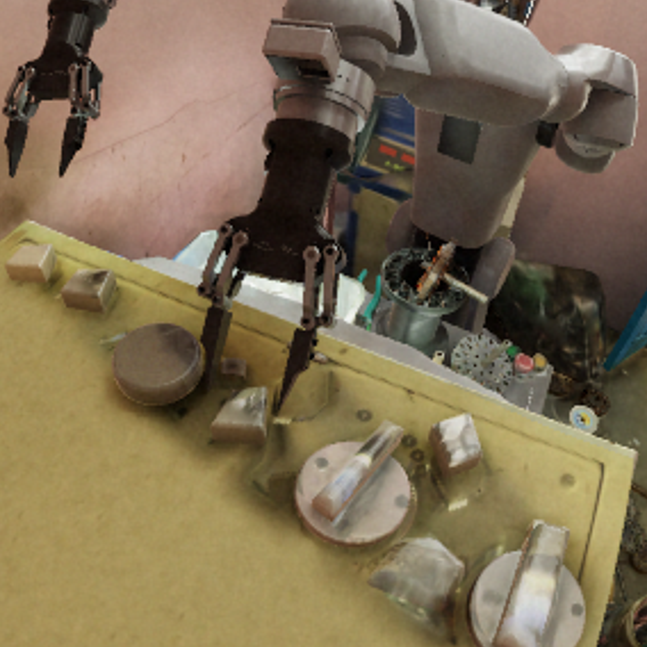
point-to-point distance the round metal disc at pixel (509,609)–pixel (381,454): 0.135 m
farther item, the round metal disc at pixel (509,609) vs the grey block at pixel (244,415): the grey block
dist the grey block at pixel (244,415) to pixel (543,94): 0.390 m
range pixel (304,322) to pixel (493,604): 0.225 m
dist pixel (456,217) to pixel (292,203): 0.739 m
